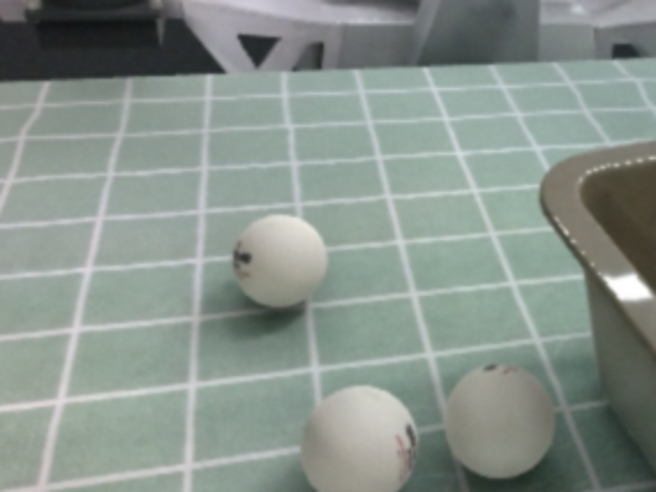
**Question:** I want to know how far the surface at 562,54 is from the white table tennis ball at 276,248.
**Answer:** 53.0 cm

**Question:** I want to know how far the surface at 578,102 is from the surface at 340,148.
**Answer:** 16.8 cm

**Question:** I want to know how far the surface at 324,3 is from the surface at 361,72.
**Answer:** 25.4 cm

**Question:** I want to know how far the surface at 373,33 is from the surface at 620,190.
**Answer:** 49.9 cm

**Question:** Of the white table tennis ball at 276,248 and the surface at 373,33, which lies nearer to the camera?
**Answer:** the white table tennis ball at 276,248

